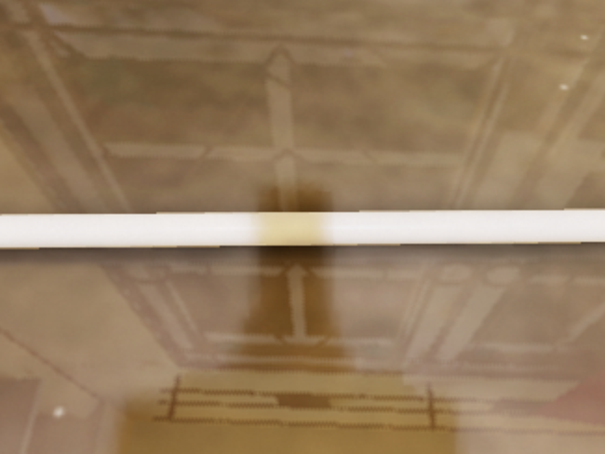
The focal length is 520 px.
Q1. For this image, determine the depth of the surface at column 21, row 293. I need it in centimeters. Round it. Spell it out.
A1. nineteen centimetres

Q2. Relative to the camera, is the surface at column 412, row 114 nearer than the surface at column 157, row 12? Reply YES or NO.
A2. YES

Q3. Is the surface at column 261, row 408 at less than 31 centimetres from the camera? Reply YES or NO.
A3. YES

Q4. Estimate the true distance between the surface at column 86, row 309 and the surface at column 261, row 408. I need it in centimeters. Round it. Spell it out.
A4. seven centimetres

Q5. Does the surface at column 362, row 436 or the surface at column 222, row 58 sit farther from the camera?
A5. the surface at column 222, row 58

Q6. Quick one: depth of the surface at column 86, row 309, in centimeters? Round it. Spell it out.
A6. nineteen centimetres

Q7. Distance between the surface at column 362, row 436 and the surface at column 222, row 58 please
I need it in centimeters. Round it. Spell it out.
A7. eighteen centimetres

